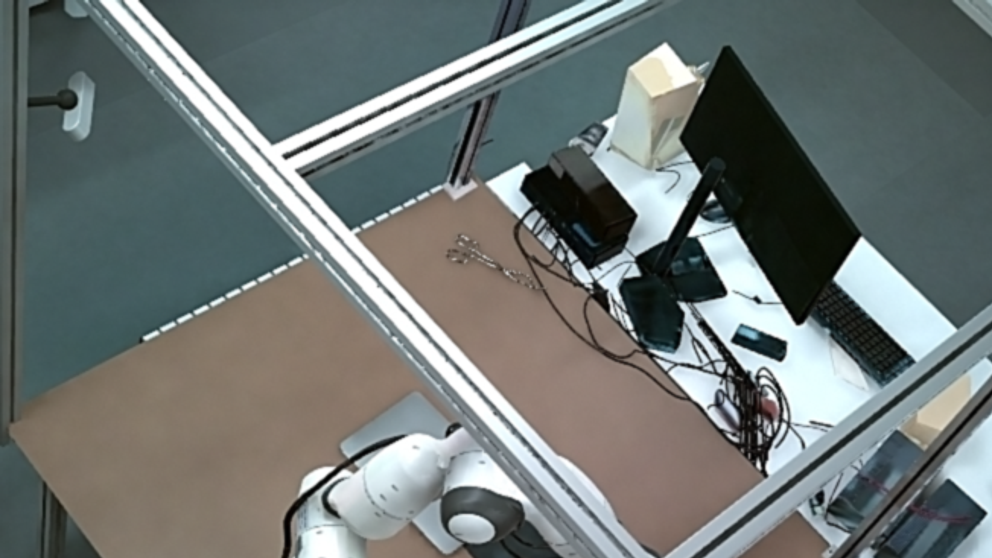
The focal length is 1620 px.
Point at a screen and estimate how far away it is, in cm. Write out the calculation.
Location: (750, 190)
Edges: (698, 171), (853, 246)
Size in pixels = sqrt((853 - 698)**2 + (246 - 171)**2) = 172 px
True size ~ 35.3 cm
Depth = focal length * true size / size in pixels = 1620 * 35.3 / 172 = 332.5 cm
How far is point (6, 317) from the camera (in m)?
2.62
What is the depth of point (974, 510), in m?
3.39
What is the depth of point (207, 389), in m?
3.06
